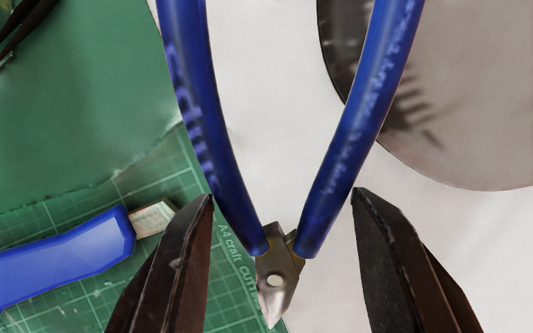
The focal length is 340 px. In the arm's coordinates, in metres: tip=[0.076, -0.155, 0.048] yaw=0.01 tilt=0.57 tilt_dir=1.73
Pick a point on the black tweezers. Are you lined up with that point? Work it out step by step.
Black tweezers: pixel (34, 7)
Where the gripper would land: (289, 164)
Error right in the picture ≈ -0.145 m
Error up in the picture ≈ 0.089 m
Picture right, in the arm's axes = (cos(yaw), sin(yaw)) = (cos(0.01), sin(0.01)) = (1.000, 0.010)
Picture up, in the arm's axes = (-sin(yaw), cos(yaw)) = (-0.010, 1.000)
Move = error right × picture right + error up × picture up = -0.145 × (1.000, 0.010) + 0.089 × (-0.010, 1.000) = (-0.146, 0.088) m
Goal = tip + move = (0.076, -0.155) + (-0.146, 0.088) = (-0.070, -0.067) m
Length of the move = √((-0.146)² + 0.088²) = 0.170 m
Lined up (within 0.02 m)? 0.170 ≥ 0.02, so no
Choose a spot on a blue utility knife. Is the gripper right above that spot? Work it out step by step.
Blue utility knife: pixel (54, 269)
Where the gripper would land: (289, 164)
Error right in the picture ≈ -0.141 m
Error up in the picture ≈ -0.063 m
Picture right, in the arm's axes = (cos(yaw), sin(yaw)) = (cos(0.01), sin(0.01)) = (1.000, 0.010)
Picture up, in the arm's axes = (-sin(yaw), cos(yaw)) = (-0.010, 1.000)
Move = error right × picture right + error up × picture up = -0.141 × (1.000, 0.010) + (-0.063) × (-0.010, 1.000) = (-0.140, -0.064) m
Goal = tip + move = (0.076, -0.155) + (-0.140, -0.064) = (-0.064, -0.219) m
Length of the move = √((-0.140)² + (-0.064)²) = 0.154 m
Lined up (within 0.02 m)? 0.154 ≥ 0.02, so no
